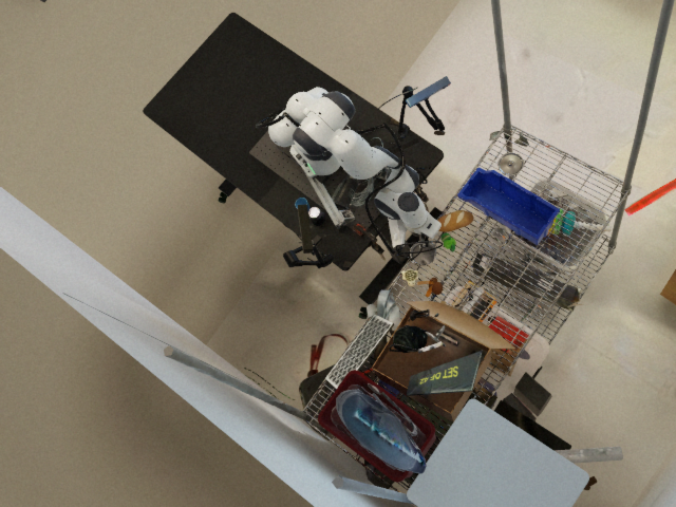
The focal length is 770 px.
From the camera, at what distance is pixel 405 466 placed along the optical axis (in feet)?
7.35

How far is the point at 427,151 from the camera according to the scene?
2988 millimetres

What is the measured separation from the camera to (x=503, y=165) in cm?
292.8

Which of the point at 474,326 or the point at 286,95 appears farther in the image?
the point at 286,95

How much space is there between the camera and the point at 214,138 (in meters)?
3.23

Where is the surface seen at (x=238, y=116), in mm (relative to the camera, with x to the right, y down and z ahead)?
(-418, -573, 3234)

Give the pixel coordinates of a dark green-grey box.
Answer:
(429,381)

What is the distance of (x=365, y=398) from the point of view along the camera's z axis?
7.754ft

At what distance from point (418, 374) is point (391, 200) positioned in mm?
580

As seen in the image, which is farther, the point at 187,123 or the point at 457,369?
the point at 187,123

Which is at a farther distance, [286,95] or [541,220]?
[286,95]

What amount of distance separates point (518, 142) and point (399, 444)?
53.09 inches

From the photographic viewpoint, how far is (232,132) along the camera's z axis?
3.22 metres

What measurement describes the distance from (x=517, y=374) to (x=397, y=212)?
0.95 meters

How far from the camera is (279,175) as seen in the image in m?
3.09

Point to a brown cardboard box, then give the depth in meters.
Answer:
[465,323], 2.711 meters

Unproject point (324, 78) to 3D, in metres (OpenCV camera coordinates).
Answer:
(-0.055, -0.723, 3.196)

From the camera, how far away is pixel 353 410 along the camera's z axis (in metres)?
2.30

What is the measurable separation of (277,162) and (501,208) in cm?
90.7
